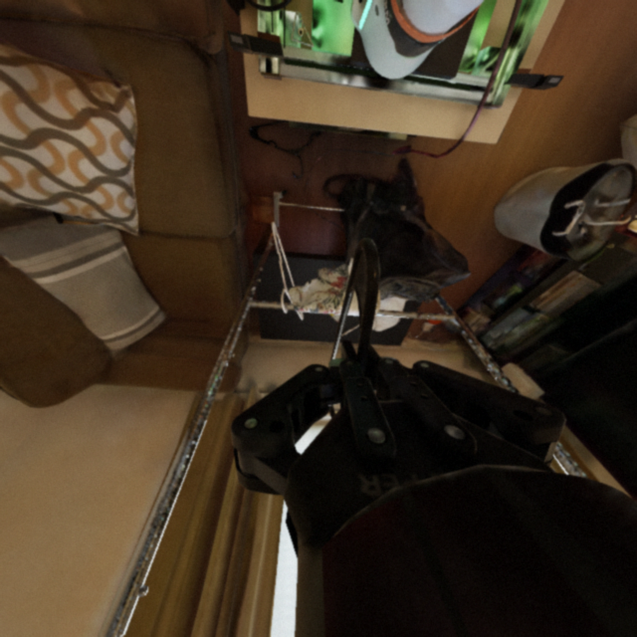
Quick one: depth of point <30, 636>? About 0.731 metres
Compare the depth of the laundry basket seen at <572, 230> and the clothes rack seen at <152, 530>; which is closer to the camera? The clothes rack
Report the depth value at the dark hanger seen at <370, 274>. About 0.111 metres
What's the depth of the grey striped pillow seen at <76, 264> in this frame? About 0.803 metres
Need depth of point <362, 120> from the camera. About 0.513 metres
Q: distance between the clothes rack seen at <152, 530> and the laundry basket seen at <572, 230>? About 2.041 metres
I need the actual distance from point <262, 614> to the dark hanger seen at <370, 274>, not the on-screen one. About 1.175 metres
